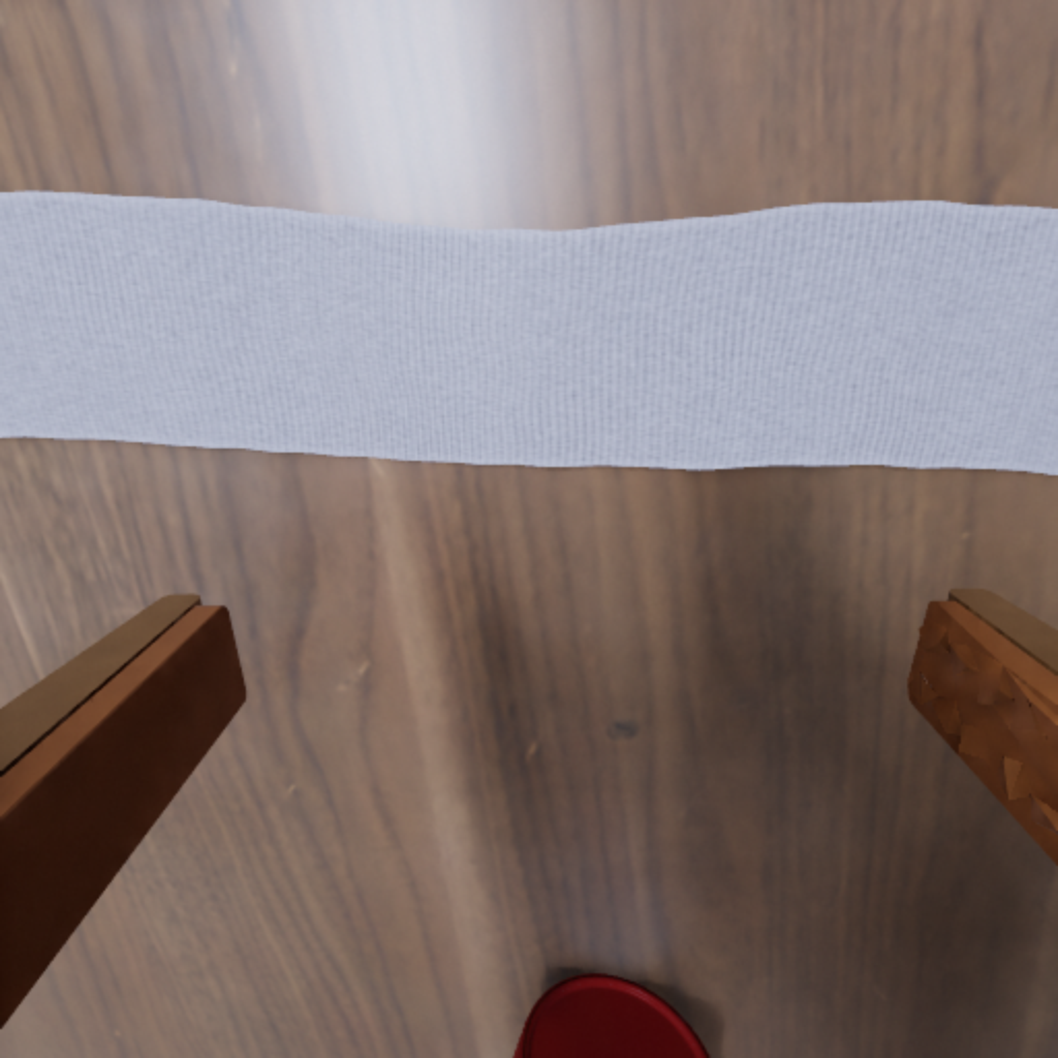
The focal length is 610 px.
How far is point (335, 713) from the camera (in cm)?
17.1
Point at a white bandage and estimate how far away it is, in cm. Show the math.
Location: (885, 327)
Edge pixels: (526, 464), (530, 229)
Apparent span = √((530 − 526)² + (464 − 229)²) = 235 px
Actual span ≈ 5.0 cm
Depth = focal length × actual span ÷ apparent span = 610 × 5.0 ÷ 235 = 13.0 cm
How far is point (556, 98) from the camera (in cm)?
12.4
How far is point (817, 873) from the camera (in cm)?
17.8
